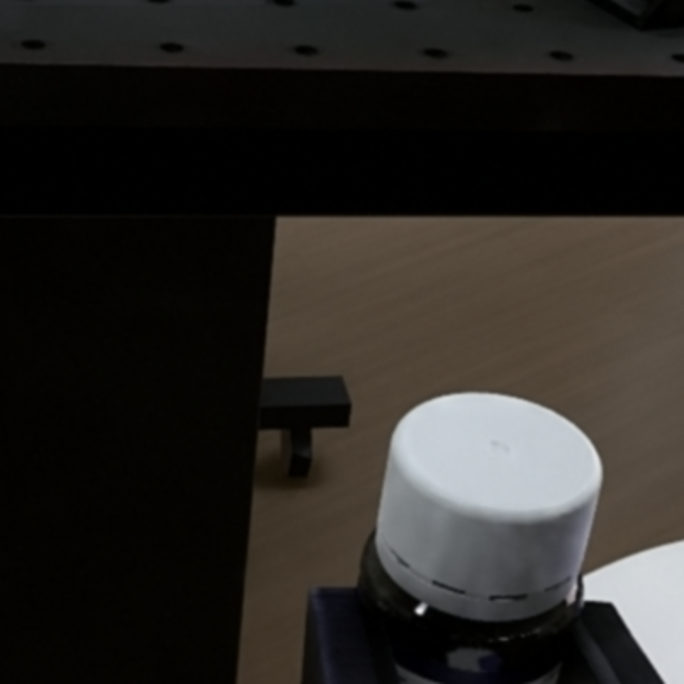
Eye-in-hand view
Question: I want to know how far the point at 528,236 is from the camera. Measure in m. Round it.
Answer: 1.93 metres

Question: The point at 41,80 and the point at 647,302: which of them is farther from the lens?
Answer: the point at 647,302

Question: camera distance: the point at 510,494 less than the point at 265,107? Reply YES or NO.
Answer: YES

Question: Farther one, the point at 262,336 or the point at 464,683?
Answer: the point at 262,336

